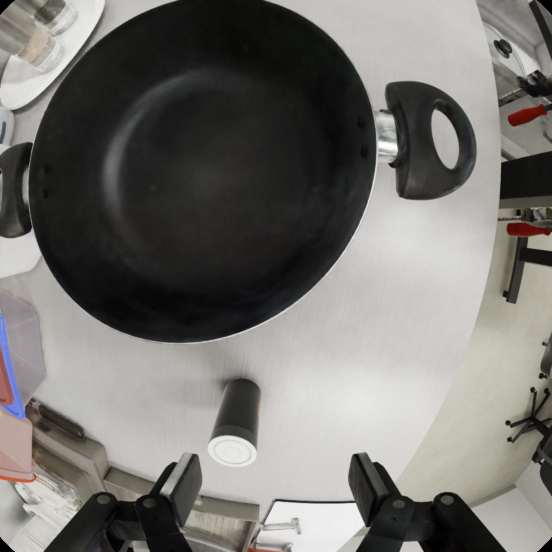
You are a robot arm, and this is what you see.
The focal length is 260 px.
Q: So how far away from us is the black pot seen at column 174, row 144 in this picture? Reply in plain English.
A: The camera sees the black pot seen at column 174, row 144 at a depth of 219 millimetres.
Q: Find the depth of the surface at column 162, row 42. Reply in plain English.
A: The distance from the camera to the surface at column 162, row 42 comes out to 145 millimetres.
Q: Find the distance between the small black jar seen at column 247, row 413 and the camera. Reply in plain English.
A: The depth of the small black jar seen at column 247, row 413 is 208 millimetres.
Q: I want to know how far the surface at column 328, row 381 is from the camera. Reply in plain English.
A: By my estimate, the surface at column 328, row 381 is 265 millimetres from the camera.
Q: please estimate depth for the gray tray seen at column 71, row 475
Reply in plain English.
A: By my estimate, the gray tray seen at column 71, row 475 is 238 millimetres from the camera.
Q: In terms of distance to the camera, which is greater: the surface at column 308, row 215 or the surface at column 87, row 377? Reply in plain English.
A: Of the two, the surface at column 308, row 215 and the surface at column 87, row 377, the farther is the surface at column 87, row 377.
